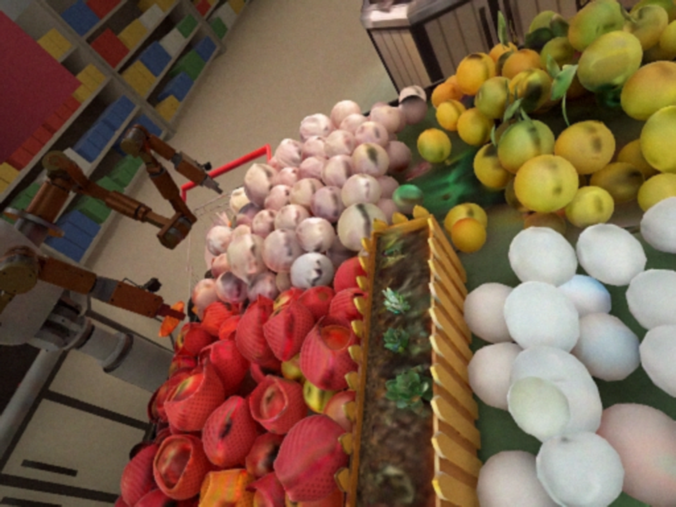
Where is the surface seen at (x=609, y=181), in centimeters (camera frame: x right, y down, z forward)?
(39.4, -10.5, 56.5)

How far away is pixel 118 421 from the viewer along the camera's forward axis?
2.077 meters

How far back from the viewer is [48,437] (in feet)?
5.922

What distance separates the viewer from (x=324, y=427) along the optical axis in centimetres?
45.0

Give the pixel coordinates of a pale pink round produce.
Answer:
(281, 247)

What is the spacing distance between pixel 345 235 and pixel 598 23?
54.2 cm

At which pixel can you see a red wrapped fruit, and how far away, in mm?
(306, 441), 436 mm

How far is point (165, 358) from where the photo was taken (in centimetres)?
155.5

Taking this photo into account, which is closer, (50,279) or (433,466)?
(433,466)

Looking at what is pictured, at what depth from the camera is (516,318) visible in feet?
1.494

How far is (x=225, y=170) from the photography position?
5.281 feet

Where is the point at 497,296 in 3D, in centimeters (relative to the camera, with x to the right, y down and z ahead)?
(21.3, 5.8, 52.2)

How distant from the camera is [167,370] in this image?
1.543 m

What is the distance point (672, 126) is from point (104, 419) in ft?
8.105

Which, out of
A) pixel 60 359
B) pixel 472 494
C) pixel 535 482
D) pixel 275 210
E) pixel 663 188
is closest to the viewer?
pixel 535 482

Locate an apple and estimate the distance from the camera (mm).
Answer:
[276,411], 580 mm

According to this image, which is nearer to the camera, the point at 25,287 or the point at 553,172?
the point at 553,172

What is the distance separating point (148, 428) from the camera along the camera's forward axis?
2.208 meters

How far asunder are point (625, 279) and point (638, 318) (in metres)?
0.053

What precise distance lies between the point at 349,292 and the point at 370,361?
11.1cm
